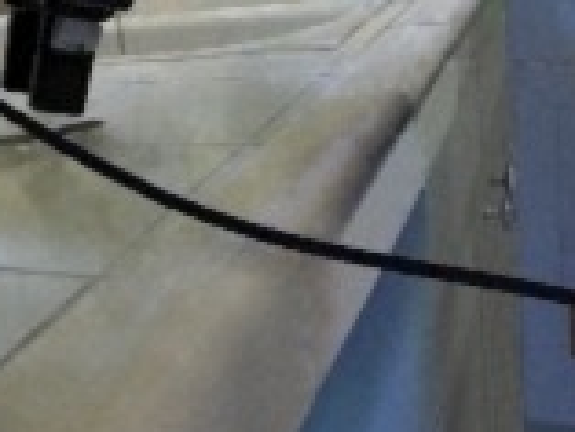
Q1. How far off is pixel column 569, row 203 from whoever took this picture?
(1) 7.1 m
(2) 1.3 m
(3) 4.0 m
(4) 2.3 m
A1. (2) 1.3 m

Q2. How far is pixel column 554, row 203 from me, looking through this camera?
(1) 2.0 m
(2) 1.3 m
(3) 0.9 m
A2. (2) 1.3 m

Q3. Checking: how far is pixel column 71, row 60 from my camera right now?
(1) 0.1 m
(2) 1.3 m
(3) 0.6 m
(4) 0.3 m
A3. (4) 0.3 m

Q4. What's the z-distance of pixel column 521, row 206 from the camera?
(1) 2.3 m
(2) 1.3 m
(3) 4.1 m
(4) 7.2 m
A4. (2) 1.3 m

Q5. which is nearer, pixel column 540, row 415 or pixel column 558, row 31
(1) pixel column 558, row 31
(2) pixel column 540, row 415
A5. (1) pixel column 558, row 31

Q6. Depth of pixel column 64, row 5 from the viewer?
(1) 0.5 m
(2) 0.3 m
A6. (2) 0.3 m

